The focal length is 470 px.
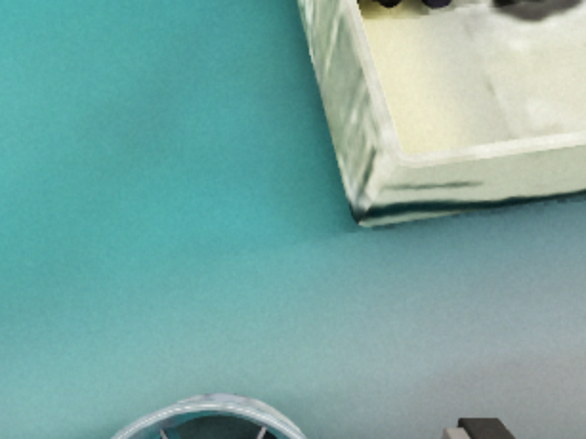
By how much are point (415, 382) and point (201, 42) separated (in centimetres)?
14.2

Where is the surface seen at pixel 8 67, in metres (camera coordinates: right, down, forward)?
(-0.108, -0.058, 0.167)

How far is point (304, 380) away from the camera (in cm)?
13.4

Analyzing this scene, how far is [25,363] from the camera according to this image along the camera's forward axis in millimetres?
126

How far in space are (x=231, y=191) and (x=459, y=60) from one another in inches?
3.77

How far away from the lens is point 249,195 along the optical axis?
0.16m

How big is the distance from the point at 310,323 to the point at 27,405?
85 millimetres

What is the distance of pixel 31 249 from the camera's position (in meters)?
0.14

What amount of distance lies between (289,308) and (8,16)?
15.9 cm

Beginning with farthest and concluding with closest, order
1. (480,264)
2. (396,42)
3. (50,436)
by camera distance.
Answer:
(396,42) > (480,264) > (50,436)

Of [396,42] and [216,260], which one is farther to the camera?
[396,42]

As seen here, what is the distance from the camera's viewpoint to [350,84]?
0.14 metres

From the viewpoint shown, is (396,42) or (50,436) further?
(396,42)

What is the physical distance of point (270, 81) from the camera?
17.7 cm

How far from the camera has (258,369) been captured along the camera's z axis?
0.440 feet

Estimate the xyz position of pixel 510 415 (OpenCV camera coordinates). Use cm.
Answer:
(6.0, 5.5, 13.8)

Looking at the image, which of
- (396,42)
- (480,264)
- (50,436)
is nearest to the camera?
(50,436)

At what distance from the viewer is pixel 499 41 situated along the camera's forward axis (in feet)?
0.61

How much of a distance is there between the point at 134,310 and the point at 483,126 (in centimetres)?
13.1

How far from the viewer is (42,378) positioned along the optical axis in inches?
4.93

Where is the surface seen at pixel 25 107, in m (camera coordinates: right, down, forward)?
(-0.098, -0.041, 0.161)

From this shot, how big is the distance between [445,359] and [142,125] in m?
0.12
